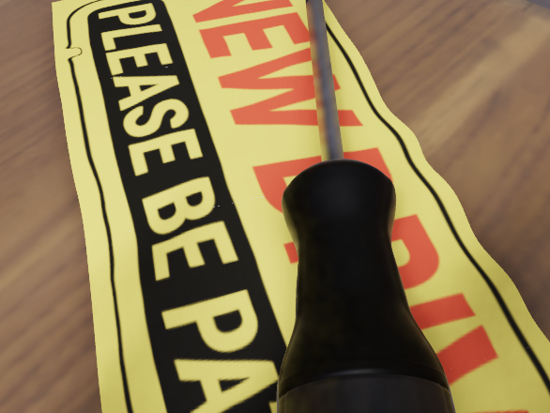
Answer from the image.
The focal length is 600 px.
The depth of point x=352, y=311 is twelve centimetres.
Point x=463, y=285 lies at roughly fifteen centimetres from the camera.
From the viewpoint of this photo, point x=104, y=375 is fourteen centimetres away.
